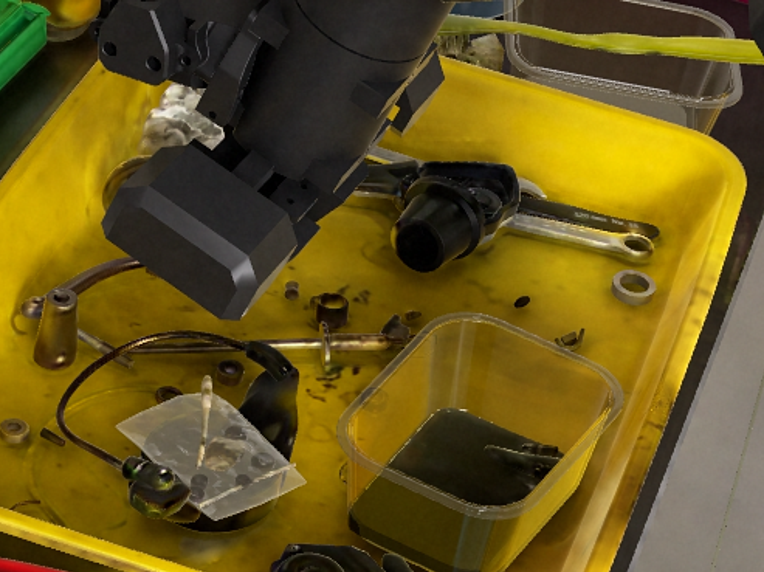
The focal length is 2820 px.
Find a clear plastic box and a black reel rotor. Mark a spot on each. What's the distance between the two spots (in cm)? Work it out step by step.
Clear plastic box: pixel (412, 472), depth: about 107.5 cm
Black reel rotor: pixel (276, 423), depth: about 105.8 cm
Difference in the image plane: about 5.4 cm
Depth difference = 107.5 - 105.8 = 1.7 cm
Total distance = sqrt(difference in the image plane^2 + depth difference^2) = sqrt(5.4^2 + 1.7^2) = 5.7 cm
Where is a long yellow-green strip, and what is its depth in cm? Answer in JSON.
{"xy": [611, 42], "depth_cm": 126.6}
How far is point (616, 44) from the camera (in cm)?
126.6
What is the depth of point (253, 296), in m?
1.011
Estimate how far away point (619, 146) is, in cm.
123.5
